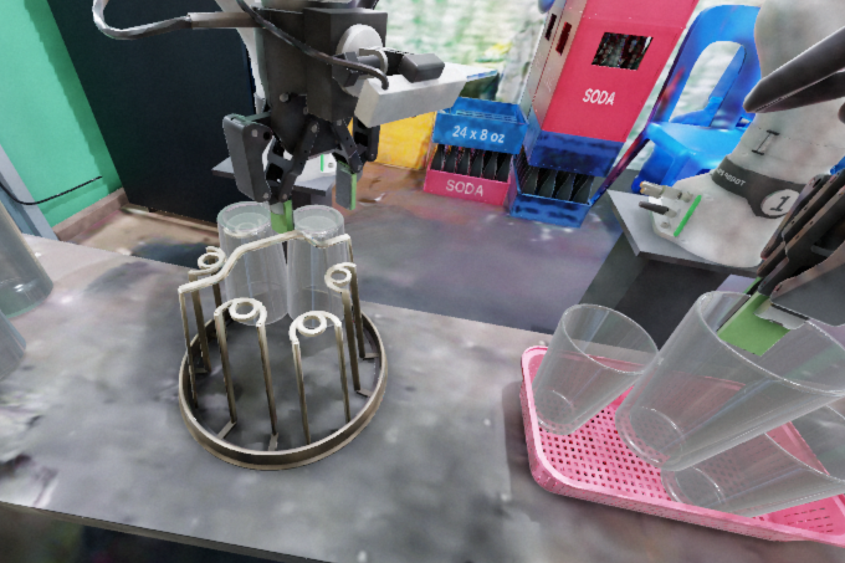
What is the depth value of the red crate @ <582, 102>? 1.31 m
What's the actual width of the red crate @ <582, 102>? 0.43 m
